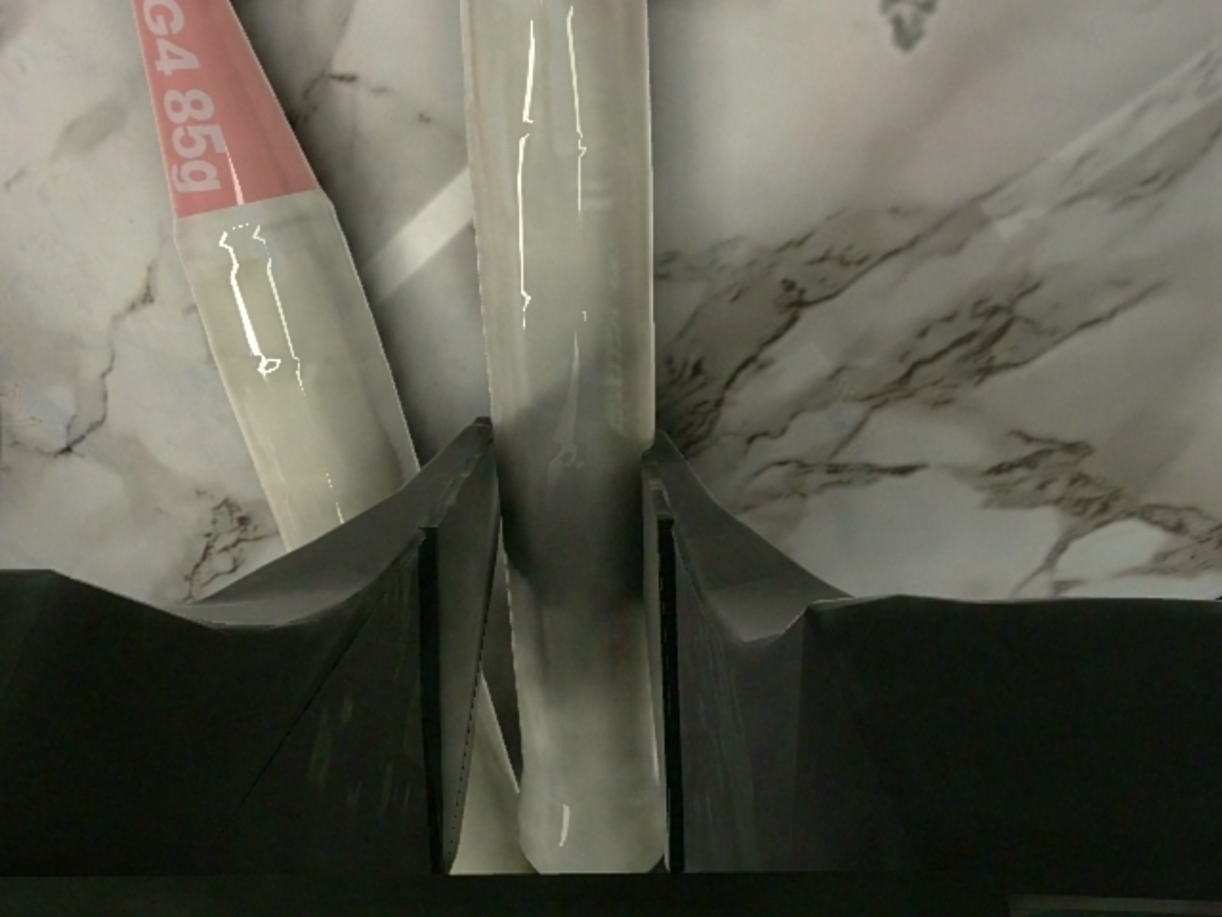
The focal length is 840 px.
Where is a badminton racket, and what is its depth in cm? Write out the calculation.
Pixel: (226, 130)
Edge pixels: (189, 284), (341, 230)
Size in the image = sqrt((341 - 189)**2 + (284 - 230)**2) = 161 px
Real size ~ 2.5 cm
Depth = focal length * real size / size in the image = 840 * 2.5 / 161 = 13.0 cm
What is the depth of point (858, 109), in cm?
12.6
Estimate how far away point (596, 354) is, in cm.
12.3
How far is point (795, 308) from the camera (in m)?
0.139
